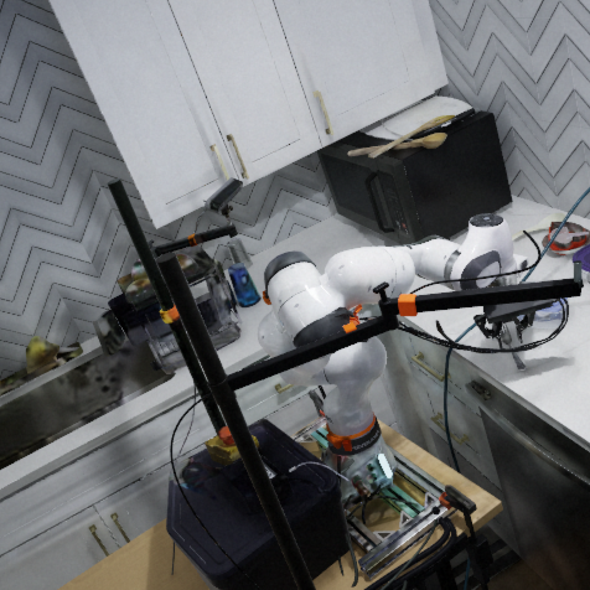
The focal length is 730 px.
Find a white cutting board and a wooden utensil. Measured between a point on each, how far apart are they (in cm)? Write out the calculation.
White cutting board: pixel (436, 108), depth ≈ 238.1 cm
Wooden utensil: pixel (434, 120), depth ≈ 227.6 cm
Gap in the image plane ≈ 7.3 cm
Depth gap = 238.1 - 227.6 = 10.5 cm
Total distance = √(gap in the image plane² + depth gap²) = √(7.3² + 10.5²) = 12.8 cm
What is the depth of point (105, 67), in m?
2.078
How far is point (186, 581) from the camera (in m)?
1.727
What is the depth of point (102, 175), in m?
2.490
